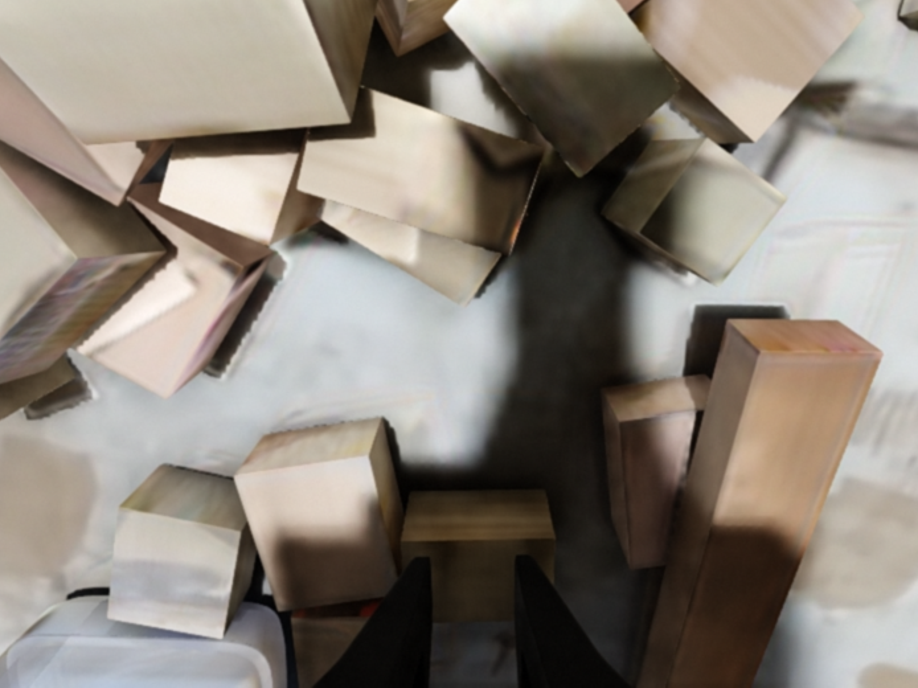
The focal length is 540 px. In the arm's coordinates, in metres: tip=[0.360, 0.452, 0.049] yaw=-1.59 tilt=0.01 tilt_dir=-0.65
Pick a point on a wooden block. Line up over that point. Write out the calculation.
Wooden block: pixel (287, 480)
Going straight down, the gripper lands at: (472, 564)
Error right in the picture ≈ -0.033 m
Error up in the picture ≈ 0.019 m
Picture right, in the arm's axes = (cos(yaw), sin(yaw)) = (cos(-1.59), sin(-1.59)) = (-0.019, -1.000)
Picture up, in the arm's axes = (-sin(yaw), cos(yaw)) = (1.000, -0.019)
Move = error right × picture right + error up × picture up = -0.033 × (-0.019, -1.000) + 0.019 × (1.000, -0.019) = (0.020, 0.033) m
New position = tip + move = (0.360, 0.452) + (0.020, 0.033) = (0.380, 0.485) m
Distance to move = √(0.020² + 0.033²) = 0.039 m
Lined up before moving (within 0.02 m)? 0.039 ≥ 0.02, so no
